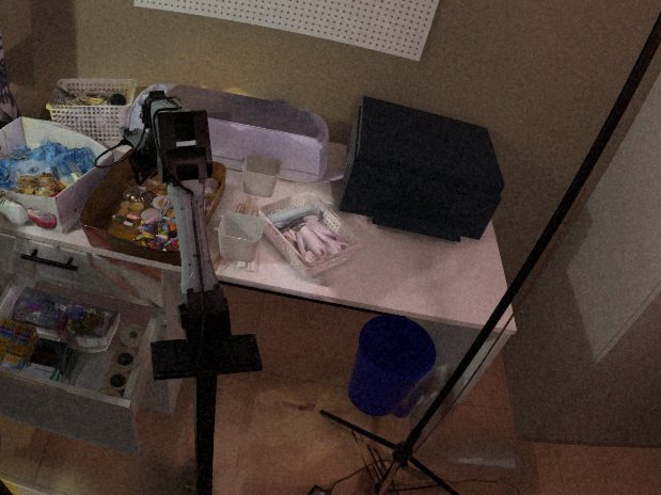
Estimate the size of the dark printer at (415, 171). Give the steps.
Actual size ≈ 42.7 cm
Edge pixels: (346, 153), (500, 193)
Apparent size = √((500 − 346)² + (193 − 153)²) = 159 px
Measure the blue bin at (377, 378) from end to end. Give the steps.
Actual size ≈ 35.9 cm
Edge pixels: (351, 400), (417, 324)
Apparent size = √((417 − 351)² + (400 − 324)²) = 101 px
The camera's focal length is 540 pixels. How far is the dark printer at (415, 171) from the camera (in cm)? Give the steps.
Distance = focal length × actual size / apparent size = 540 × 42.7 / 159 = 145.0 cm
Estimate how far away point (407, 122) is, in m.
1.465
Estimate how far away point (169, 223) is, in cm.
121.5
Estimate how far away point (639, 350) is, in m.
1.455
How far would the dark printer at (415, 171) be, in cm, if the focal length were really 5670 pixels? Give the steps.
Distance = focal length × actual size / apparent size = 5670 × 42.7 / 159 = 1522.7 cm
